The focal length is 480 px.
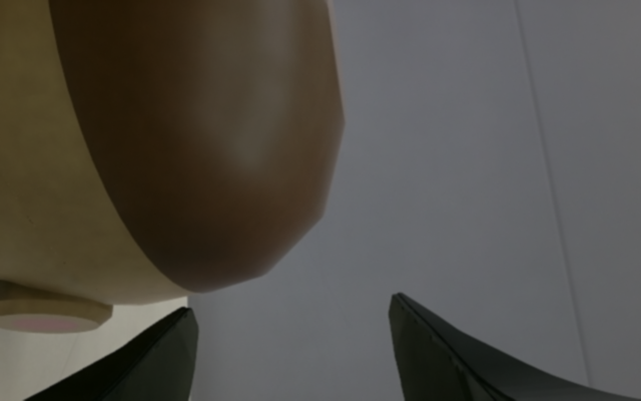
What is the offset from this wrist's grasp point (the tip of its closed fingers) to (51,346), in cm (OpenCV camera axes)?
(-16.8, 6.8, 17.5)

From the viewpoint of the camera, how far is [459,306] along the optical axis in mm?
520

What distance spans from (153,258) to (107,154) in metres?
0.038

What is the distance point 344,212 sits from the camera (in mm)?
560

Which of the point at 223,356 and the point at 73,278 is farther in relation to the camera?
the point at 223,356

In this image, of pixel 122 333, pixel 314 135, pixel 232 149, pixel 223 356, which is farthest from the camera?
pixel 223 356

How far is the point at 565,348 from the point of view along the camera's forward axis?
1.629 ft

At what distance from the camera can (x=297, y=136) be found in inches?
5.91

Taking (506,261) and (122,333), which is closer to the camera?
(122,333)

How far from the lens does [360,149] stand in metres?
0.573

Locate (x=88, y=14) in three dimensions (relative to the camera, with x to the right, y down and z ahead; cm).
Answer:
(-5.5, -4.4, 11.4)

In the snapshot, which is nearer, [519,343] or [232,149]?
[232,149]

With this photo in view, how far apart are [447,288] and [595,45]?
334mm

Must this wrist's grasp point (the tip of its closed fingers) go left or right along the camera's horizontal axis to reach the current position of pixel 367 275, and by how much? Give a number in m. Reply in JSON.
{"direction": "right", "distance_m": 0.061}

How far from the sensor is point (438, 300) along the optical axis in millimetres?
524

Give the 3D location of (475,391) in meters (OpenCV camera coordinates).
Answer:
(0.026, 0.033, 0.082)

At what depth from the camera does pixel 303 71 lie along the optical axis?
0.494 ft

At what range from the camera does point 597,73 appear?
0.553 metres

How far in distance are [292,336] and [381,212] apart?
173 mm

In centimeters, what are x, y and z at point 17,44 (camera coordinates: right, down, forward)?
(-7.3, -3.7, 11.5)

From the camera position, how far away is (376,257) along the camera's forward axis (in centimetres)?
54.3

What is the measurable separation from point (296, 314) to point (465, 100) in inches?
12.51

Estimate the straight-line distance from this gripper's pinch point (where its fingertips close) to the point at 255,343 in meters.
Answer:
0.429

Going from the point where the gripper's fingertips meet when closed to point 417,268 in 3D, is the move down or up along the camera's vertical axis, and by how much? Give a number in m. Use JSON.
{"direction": "down", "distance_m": 0.048}

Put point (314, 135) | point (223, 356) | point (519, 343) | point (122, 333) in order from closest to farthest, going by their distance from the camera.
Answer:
point (314, 135)
point (122, 333)
point (519, 343)
point (223, 356)

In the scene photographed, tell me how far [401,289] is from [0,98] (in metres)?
0.464

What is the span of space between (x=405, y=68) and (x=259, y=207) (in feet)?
1.578
